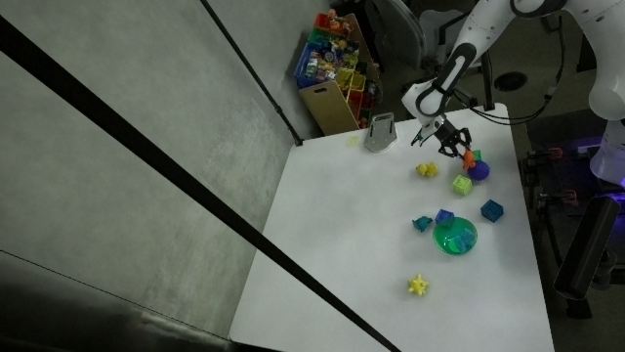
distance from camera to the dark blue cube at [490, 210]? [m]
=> 1.18
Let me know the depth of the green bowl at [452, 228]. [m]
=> 1.23
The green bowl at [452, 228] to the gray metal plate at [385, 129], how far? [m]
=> 0.70
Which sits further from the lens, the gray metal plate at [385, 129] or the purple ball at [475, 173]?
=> gray metal plate
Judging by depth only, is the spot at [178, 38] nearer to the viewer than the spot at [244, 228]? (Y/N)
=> N
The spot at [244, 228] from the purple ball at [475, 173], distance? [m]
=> 1.23
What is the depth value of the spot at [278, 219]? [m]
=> 1.74
